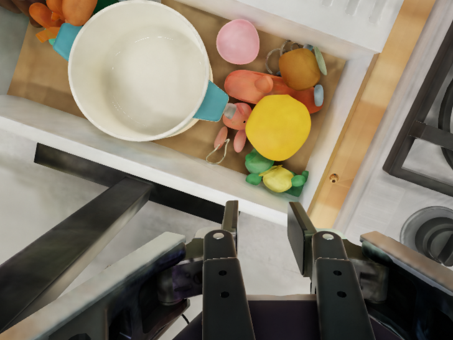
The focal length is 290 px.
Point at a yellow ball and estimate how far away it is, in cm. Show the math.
Position in the image: (274, 115)
Opposite edges: (260, 153), (296, 99)
Apparent span = sqrt((296 - 260)**2 + (153 - 99)**2) = 65 px
Actual span ~ 6.2 cm
Distance = focal length * actual span / apparent span = 290 * 6.2 / 65 = 27.7 cm
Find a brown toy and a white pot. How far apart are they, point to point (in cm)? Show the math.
Brown toy: at (303, 62), depth ~ 26.5 cm
White pot: at (127, 97), depth ~ 30.6 cm
Difference across the image ~ 18.3 cm
Depth difference = 30.6 - 26.5 = 4.1 cm
Total distance = sqrt(difference across the image**2 + depth difference**2) = sqrt(18.3**2 + 4.1**2) = 18.8 cm
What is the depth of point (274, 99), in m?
0.27
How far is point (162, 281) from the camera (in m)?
0.10
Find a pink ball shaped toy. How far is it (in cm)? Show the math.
Position in the image: (240, 40)
Opposite edges: (238, 19), (238, 63)
Apparent span = 63 - 19 = 44 px
Actual span ~ 4.0 cm
Distance = focal length * actual span / apparent span = 290 * 4.0 / 44 = 26.4 cm
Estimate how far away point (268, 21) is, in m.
0.24
